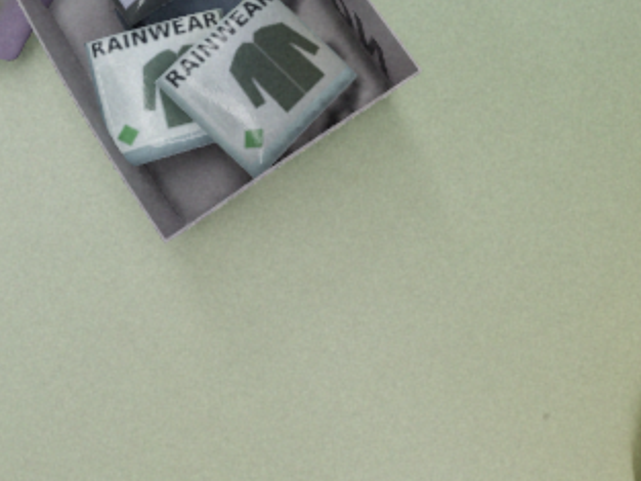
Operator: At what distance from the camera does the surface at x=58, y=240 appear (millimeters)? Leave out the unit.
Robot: 578
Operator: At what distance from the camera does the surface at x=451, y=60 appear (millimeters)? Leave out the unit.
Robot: 623
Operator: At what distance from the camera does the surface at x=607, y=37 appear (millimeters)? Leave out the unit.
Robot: 651
